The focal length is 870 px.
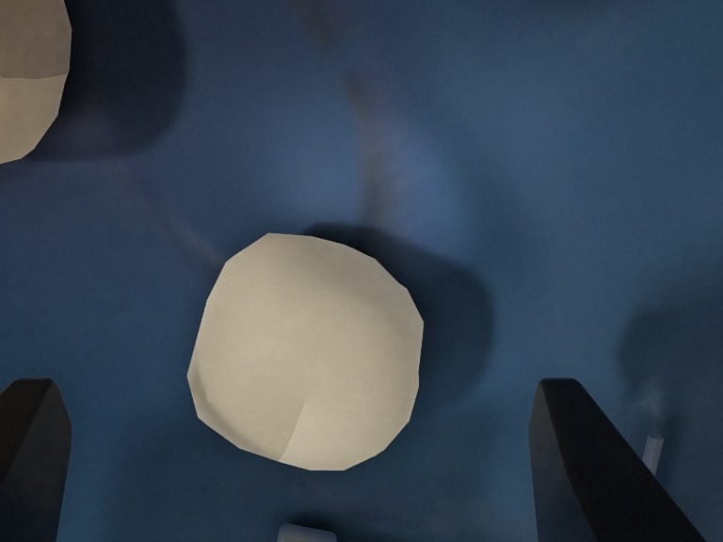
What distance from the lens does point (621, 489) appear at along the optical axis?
0.080m

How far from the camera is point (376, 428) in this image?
0.342 ft

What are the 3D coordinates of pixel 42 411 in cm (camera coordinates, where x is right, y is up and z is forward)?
(-3.4, -1.5, 9.1)

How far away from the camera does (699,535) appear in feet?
0.247

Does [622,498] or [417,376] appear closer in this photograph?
[622,498]

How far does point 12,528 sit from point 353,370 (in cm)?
3.9

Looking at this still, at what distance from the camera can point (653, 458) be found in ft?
0.430

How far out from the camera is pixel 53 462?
0.094 metres

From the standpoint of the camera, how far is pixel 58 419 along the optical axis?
0.096 metres

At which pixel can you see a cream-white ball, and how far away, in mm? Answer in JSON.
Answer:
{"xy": [294, 324], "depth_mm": 99}

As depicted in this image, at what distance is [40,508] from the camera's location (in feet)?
0.298

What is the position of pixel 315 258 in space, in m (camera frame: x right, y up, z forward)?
(-0.006, 0.002, 0.108)

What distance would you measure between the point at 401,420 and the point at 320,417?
0.042 feet

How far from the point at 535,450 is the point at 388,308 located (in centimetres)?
2.4

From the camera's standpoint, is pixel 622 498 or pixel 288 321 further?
pixel 288 321

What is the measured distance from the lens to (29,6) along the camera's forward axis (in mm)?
97

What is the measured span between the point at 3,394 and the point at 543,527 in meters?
0.059
